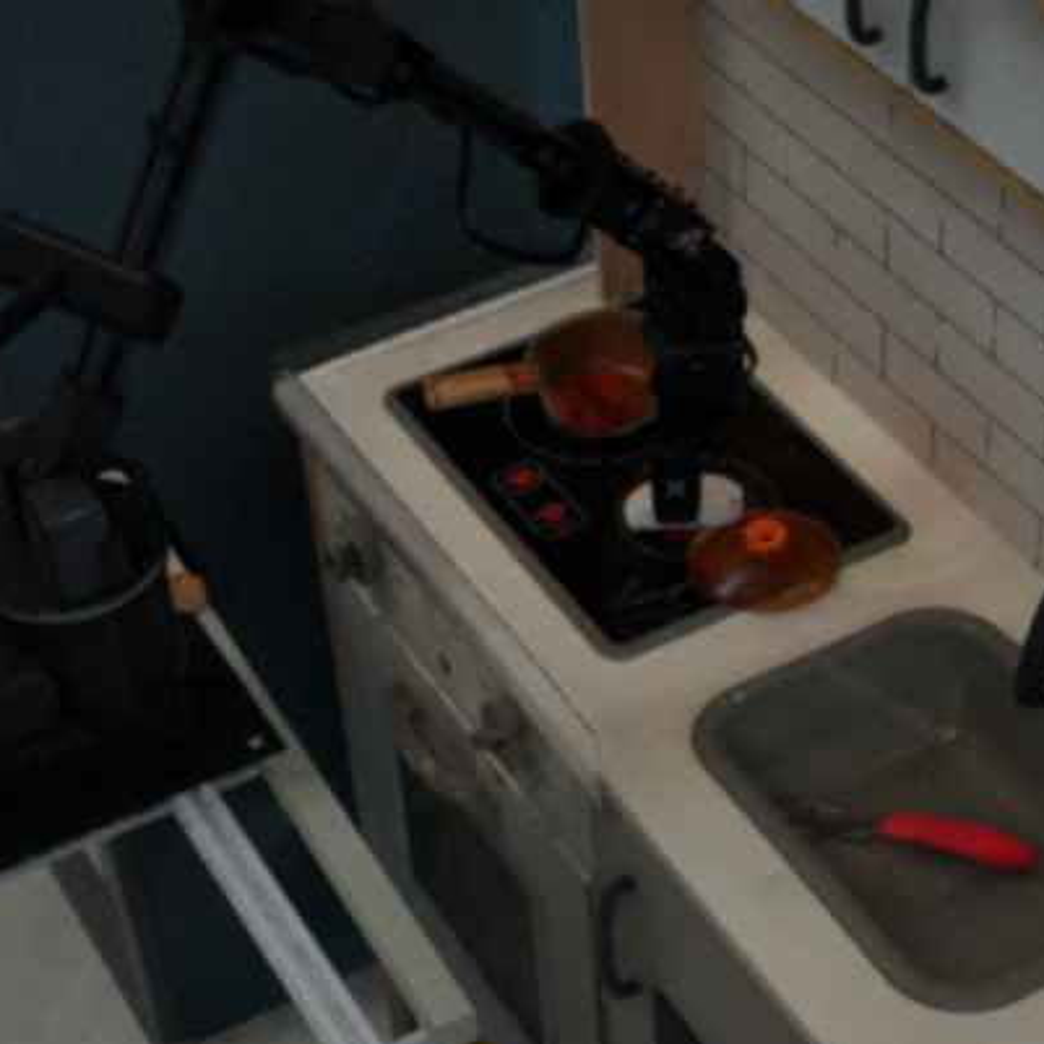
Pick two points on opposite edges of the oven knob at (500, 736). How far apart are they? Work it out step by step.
True span ≈ 4.2 cm
Endpoints: (484, 703), (517, 770)
Apparent span = √((517 - 484)² + (770 - 703)²) = 75 px
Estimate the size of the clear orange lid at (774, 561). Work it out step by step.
True span ≈ 8.4 cm
Endpoints: (687, 561), (843, 561)
Apparent span = 843 - 687 = 156 px
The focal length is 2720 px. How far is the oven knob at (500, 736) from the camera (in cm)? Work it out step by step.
Distance from the camera = focal length × true span / apparent span = 2720 × 4.2 / 75 = 152.3 cm
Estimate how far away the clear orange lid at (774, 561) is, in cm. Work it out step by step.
Distance from the camera = focal length × true span / apparent span = 2720 × 8.4 / 156 = 146.5 cm
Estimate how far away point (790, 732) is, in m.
1.43
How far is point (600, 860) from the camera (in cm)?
145.2
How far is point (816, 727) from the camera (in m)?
1.44
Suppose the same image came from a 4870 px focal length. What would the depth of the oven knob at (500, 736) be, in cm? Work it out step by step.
Distance from the camera = focal length × true span / apparent span = 4870 × 4.2 / 75 = 272.7 cm
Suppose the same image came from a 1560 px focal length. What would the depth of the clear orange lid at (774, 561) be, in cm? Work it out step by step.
Distance from the camera = focal length × true span / apparent span = 1560 × 8.4 / 156 = 84.0 cm
